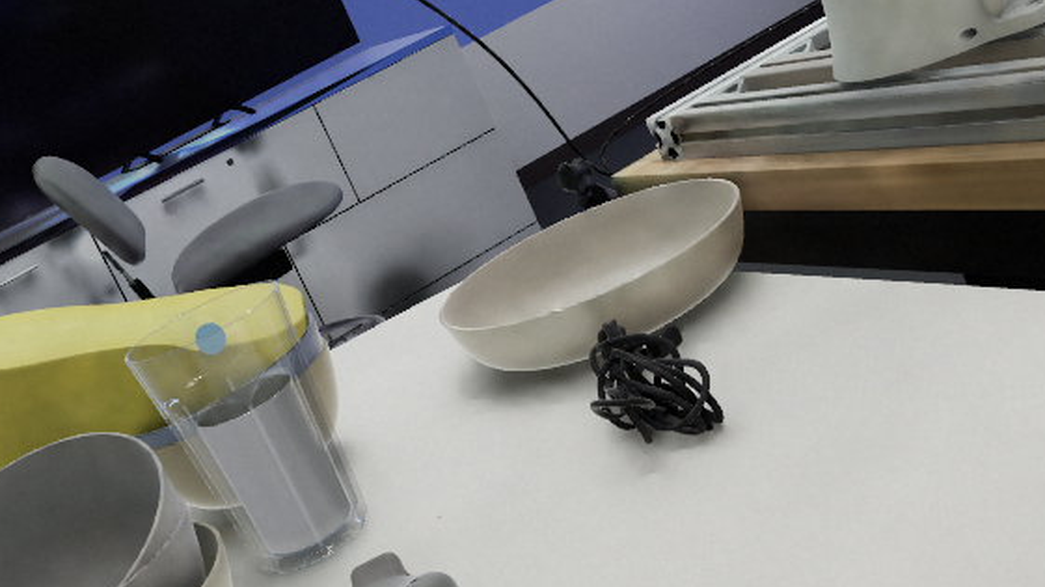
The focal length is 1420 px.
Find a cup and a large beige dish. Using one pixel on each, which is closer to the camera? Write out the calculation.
Cup: pixel (267, 433), depth ~ 76.8 cm
Large beige dish: pixel (669, 265), depth ~ 86.3 cm
Comparison: 76.8 < 86.3
Answer: cup
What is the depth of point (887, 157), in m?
0.905
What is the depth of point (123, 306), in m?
0.948
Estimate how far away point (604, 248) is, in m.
1.064
